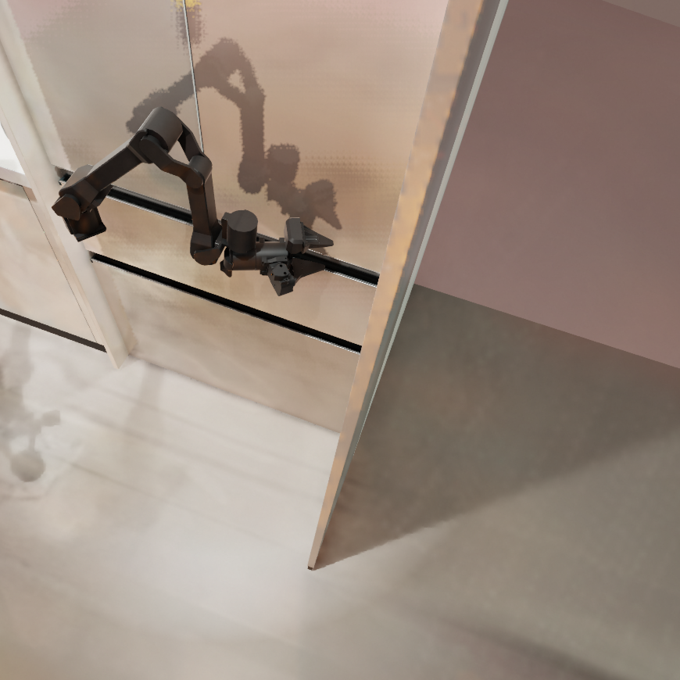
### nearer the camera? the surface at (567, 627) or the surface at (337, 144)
the surface at (337, 144)

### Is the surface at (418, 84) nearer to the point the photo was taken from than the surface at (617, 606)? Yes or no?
yes

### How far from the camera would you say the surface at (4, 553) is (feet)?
5.1 feet

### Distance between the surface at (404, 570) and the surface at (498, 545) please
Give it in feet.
1.0 feet

